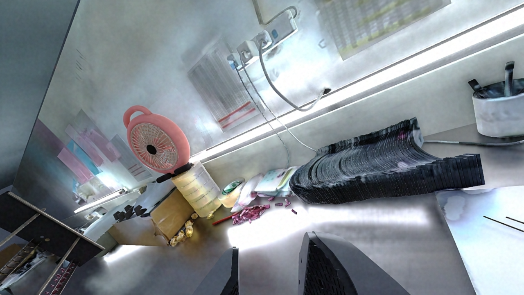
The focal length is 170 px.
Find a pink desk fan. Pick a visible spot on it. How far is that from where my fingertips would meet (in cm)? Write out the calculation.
Where the fingertips would meet: pixel (268, 249), depth ≈ 8.1 cm
Pink desk fan: pixel (143, 132), depth ≈ 60.5 cm
Ahead = object depth - fingertip depth = 60.5 - 8.1 = 52.4 cm
Right of the fingertips ≈ -43.0 cm
Down from the fingertips ≈ -10.4 cm
Total distance = √(ahead² + right² + down²) = √(52.4² + (-43.0)² + (-10.4)²) = 68.6 cm
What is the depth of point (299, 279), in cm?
7.5
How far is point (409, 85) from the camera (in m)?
0.40
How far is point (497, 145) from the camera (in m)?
0.32
